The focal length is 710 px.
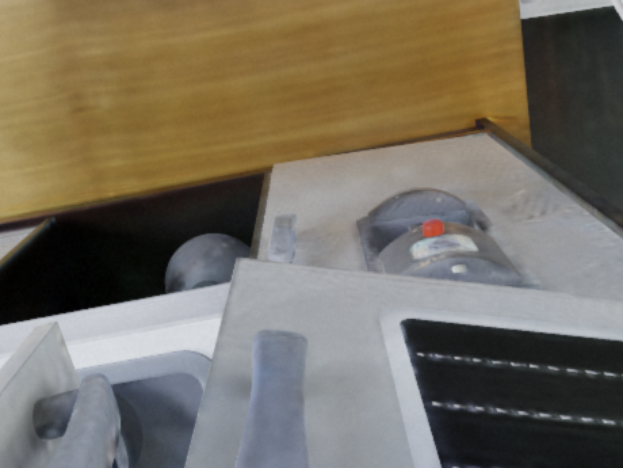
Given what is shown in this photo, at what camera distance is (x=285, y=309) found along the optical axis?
0.340 meters

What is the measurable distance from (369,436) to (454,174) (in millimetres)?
525

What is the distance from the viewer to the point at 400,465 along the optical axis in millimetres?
241

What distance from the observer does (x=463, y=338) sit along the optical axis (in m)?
0.335

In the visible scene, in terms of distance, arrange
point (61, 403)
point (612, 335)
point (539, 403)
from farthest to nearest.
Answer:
point (612, 335) → point (539, 403) → point (61, 403)

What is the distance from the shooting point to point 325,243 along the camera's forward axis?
60.5 cm

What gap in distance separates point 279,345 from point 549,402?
116mm

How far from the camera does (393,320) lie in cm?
34.3

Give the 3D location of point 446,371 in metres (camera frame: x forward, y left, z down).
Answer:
(0.304, -0.056, 0.056)

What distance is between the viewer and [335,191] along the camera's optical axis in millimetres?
748

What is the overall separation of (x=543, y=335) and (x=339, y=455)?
149 mm

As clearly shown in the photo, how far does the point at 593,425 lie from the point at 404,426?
0.247ft

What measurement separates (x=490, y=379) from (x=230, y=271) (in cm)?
59.9

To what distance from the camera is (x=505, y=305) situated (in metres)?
0.377

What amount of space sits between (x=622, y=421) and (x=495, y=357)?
56 millimetres

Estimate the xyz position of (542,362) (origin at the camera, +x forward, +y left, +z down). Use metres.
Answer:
(0.321, -0.102, 0.055)

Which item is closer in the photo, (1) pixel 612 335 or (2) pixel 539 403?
(2) pixel 539 403

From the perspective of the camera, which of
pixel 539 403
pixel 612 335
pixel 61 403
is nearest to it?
pixel 61 403

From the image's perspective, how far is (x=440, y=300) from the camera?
37.3cm

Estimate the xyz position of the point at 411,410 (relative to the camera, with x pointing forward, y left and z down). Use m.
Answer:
(0.273, -0.037, 0.064)

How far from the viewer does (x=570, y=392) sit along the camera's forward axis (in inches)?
11.80
